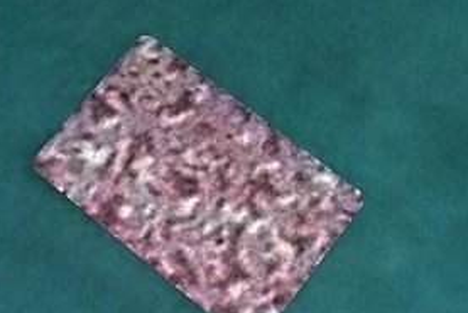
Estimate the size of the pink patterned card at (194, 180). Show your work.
True span ≈ 8.5 cm
Edge pixels: (87, 95), (310, 273)
Span in the image = √((310 − 87)² + (273 − 95)²) = 285 px
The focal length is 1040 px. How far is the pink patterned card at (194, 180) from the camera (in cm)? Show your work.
Distance from the camera = focal length × true span ÷ span in the image = 1040 × 8.5 ÷ 285 = 31.0 cm
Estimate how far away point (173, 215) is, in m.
0.302
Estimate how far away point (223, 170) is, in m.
0.308
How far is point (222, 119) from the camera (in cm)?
31.4
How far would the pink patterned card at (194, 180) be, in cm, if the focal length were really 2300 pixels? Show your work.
Distance from the camera = focal length × true span ÷ span in the image = 2300 × 8.5 ÷ 285 = 68.6 cm
